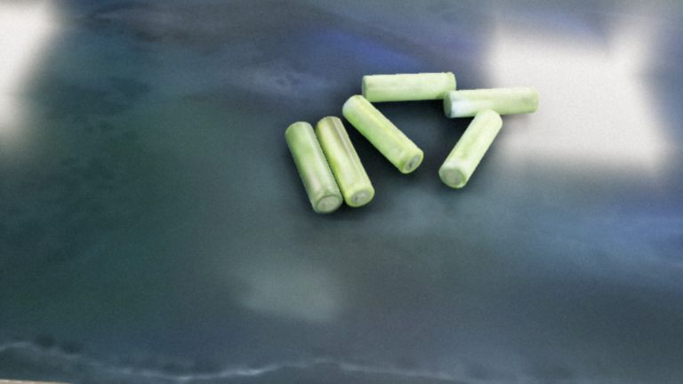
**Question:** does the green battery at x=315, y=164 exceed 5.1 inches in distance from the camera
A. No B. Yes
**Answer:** B

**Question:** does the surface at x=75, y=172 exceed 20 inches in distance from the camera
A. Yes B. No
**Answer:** B

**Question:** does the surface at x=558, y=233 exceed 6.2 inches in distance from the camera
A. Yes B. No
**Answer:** A

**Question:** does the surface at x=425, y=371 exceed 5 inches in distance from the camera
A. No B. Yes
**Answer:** B

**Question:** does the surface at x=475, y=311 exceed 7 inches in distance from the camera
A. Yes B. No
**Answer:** A

